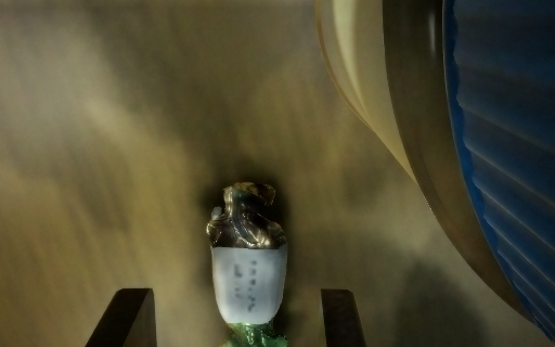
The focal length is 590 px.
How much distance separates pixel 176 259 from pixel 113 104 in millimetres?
45

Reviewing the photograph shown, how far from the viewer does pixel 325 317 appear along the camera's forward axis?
0.11 m

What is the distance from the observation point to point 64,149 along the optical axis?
153mm

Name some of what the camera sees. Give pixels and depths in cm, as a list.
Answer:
- small wrapped mint [262,249]: 14.8 cm

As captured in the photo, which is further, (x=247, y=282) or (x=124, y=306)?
(x=247, y=282)

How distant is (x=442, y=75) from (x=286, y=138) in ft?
0.35

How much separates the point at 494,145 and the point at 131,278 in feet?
0.48

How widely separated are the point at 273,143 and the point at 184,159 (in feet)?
0.08

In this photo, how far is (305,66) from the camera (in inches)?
5.82

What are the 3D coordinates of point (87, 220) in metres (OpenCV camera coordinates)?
(-0.051, 0.013, 0.159)

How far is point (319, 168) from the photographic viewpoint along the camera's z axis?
15.5 centimetres

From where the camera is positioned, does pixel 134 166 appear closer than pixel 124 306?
No

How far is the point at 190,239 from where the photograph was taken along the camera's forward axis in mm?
160

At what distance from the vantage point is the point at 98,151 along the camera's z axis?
15.4 cm

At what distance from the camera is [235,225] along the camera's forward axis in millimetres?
146

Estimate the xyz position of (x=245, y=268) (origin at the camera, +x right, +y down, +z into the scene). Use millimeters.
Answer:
(-8, 24, 149)

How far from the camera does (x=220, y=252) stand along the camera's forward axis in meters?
0.15
